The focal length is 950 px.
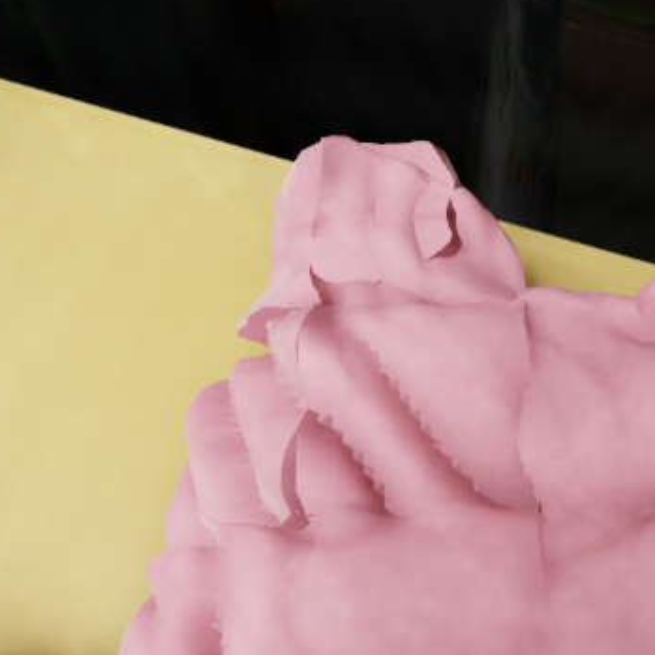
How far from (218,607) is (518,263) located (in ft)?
0.466

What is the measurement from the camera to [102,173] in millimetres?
405

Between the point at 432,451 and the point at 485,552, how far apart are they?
0.037 meters

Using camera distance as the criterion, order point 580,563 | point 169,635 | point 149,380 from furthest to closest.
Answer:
1. point 149,380
2. point 169,635
3. point 580,563

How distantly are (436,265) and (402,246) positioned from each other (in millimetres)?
12

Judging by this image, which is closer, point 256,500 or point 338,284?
point 256,500

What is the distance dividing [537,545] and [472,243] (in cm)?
11.4

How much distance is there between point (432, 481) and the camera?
238 millimetres

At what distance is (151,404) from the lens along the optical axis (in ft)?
1.126

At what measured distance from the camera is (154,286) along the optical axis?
0.371 metres

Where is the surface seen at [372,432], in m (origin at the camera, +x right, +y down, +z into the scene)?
(0.012, 0.027, 0.246)

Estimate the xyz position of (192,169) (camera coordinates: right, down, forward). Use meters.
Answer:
(-0.055, -0.065, 0.402)

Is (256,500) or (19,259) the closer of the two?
(256,500)

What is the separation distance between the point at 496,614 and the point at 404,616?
0.021m

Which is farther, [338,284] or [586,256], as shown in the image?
[586,256]

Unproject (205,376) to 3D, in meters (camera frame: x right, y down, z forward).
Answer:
(-0.044, 0.018, 0.348)

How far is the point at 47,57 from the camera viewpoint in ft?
2.462

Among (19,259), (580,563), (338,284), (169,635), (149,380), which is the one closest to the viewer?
(580,563)

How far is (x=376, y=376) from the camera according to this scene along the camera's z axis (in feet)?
0.844

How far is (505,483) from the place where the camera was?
0.791 ft

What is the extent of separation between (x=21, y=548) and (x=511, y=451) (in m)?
0.173

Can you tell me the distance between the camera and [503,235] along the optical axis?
0.308 metres

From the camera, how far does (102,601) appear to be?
305 mm
